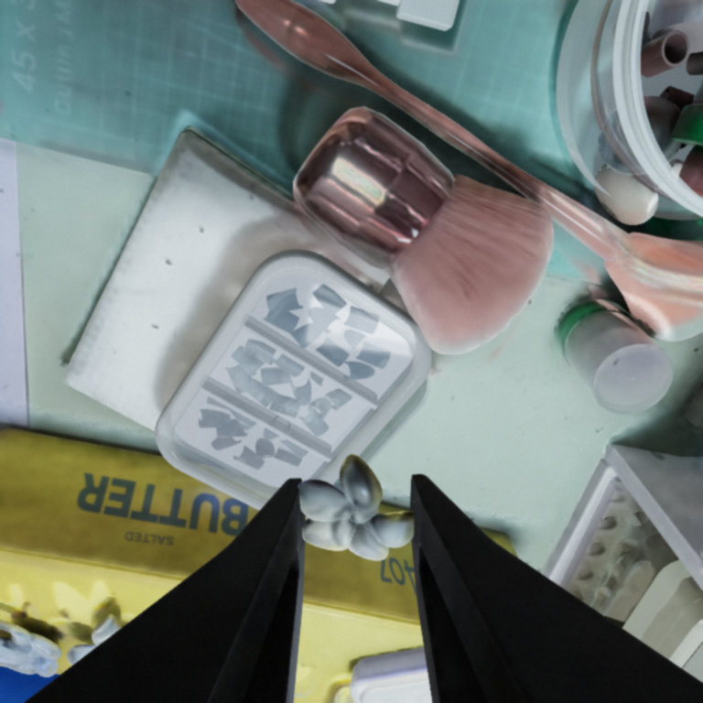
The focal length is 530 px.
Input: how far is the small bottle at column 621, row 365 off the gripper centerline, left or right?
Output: Right: 8.9 centimetres.
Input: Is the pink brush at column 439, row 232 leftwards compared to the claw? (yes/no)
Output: No.
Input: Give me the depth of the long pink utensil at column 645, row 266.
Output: Approx. 17.6 centimetres.
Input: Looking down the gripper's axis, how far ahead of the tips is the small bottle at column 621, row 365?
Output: Approx. 6.5 centimetres.
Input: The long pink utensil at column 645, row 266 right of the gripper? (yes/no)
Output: Yes.
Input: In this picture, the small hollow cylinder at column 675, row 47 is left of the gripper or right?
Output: Right.
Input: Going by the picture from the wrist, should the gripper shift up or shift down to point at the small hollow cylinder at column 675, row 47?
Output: Up.
